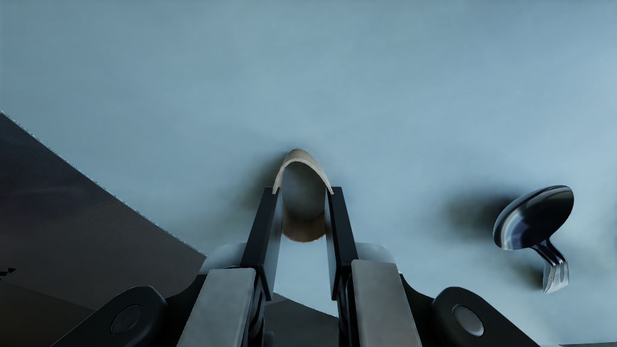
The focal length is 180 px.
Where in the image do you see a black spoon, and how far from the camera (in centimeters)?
(529, 225), 10.4 centimeters

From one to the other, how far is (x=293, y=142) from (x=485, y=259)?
157mm

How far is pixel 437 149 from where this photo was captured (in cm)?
8.1

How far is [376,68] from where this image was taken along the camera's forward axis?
0.06m

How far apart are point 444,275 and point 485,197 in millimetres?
77

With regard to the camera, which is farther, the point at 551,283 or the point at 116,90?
the point at 551,283

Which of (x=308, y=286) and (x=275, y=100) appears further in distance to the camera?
(x=308, y=286)

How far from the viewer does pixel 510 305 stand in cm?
17.0

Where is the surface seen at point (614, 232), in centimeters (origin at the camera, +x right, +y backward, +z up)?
(18.8, -11.4, -3.7)

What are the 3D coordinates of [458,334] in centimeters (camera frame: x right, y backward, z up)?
(3.0, -3.6, -3.2)

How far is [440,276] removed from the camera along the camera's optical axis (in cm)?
14.0

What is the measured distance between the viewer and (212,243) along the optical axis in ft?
0.38

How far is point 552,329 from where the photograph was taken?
0.21 m

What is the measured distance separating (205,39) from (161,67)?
0.02 m

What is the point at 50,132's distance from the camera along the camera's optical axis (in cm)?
7.4

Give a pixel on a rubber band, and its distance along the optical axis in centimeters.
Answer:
(298,231), 9.8 centimeters

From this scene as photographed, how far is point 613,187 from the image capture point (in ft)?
0.31

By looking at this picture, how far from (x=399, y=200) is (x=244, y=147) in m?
0.08

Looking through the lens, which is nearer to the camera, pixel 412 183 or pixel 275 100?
pixel 275 100
